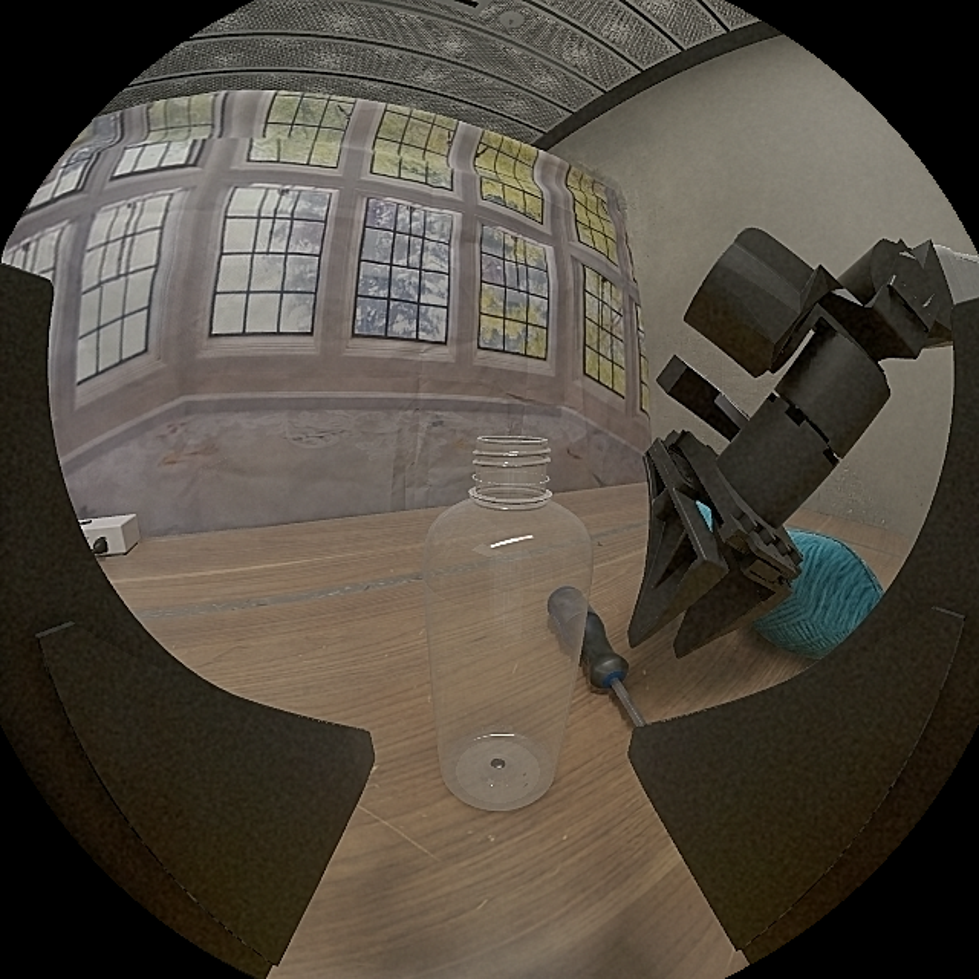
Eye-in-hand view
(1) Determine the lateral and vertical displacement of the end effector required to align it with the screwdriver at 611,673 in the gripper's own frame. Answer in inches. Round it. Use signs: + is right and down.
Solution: (+3, +2)
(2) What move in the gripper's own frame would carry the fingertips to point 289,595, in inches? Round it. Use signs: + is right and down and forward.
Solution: (-8, +2, +10)
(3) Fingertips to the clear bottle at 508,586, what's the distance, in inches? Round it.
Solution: 2
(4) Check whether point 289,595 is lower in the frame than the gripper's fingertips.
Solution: no
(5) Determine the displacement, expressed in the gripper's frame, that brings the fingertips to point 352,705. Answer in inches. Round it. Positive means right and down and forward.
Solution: (-4, +3, +4)
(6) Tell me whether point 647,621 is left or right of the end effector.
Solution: right
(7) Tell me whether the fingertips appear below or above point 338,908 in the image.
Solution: above
